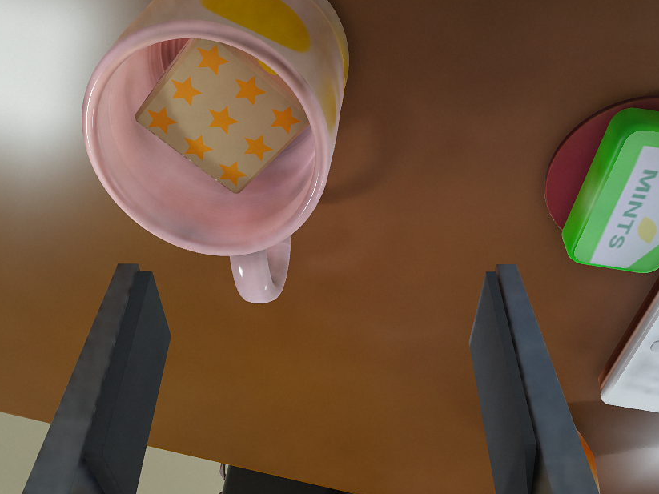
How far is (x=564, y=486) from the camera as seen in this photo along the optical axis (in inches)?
3.94

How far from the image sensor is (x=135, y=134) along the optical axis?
28.1 cm

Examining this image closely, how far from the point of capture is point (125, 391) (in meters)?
0.117

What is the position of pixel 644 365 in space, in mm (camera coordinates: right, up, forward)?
(192, -72, 397)

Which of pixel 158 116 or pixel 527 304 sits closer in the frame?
pixel 527 304

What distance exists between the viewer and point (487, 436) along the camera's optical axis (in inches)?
5.15

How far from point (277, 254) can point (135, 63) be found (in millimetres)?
116

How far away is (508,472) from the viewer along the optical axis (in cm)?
11.5

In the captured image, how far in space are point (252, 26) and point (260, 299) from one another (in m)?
0.126

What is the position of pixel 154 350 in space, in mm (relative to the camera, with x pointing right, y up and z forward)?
(-36, -21, 136)

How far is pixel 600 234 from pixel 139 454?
0.278 metres

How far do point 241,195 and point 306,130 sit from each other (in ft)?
0.163

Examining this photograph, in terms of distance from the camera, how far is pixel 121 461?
0.377 feet

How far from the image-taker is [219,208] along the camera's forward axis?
292 millimetres

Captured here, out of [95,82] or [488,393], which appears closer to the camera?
[488,393]

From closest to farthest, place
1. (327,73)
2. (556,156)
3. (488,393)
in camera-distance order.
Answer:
(488,393) < (327,73) < (556,156)

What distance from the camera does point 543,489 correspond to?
0.103 meters
